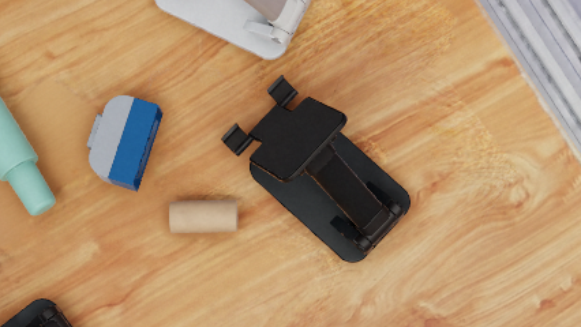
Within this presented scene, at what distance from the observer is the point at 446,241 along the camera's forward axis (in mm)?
1052

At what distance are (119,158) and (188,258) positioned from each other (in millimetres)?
92

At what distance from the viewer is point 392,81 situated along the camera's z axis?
42.29 inches

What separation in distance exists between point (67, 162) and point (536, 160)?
35.5 cm

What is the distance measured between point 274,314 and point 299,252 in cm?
5.0

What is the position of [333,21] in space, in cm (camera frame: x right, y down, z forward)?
(3.3, -10.9, 108.3)

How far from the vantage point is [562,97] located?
109.6 cm

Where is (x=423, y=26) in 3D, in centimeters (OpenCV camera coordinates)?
(10.1, -10.4, 108.1)

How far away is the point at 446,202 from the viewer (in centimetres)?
105.7

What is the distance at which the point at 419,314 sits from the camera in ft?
3.420

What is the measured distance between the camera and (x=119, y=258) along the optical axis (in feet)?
3.458

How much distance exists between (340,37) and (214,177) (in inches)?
5.69

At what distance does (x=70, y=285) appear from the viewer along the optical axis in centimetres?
105.1

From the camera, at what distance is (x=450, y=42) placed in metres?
1.079

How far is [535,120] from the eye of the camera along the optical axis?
1.067 metres

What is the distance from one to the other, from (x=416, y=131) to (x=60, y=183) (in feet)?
0.899

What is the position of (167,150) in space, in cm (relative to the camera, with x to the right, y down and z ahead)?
(-9.4, -1.0, 106.8)
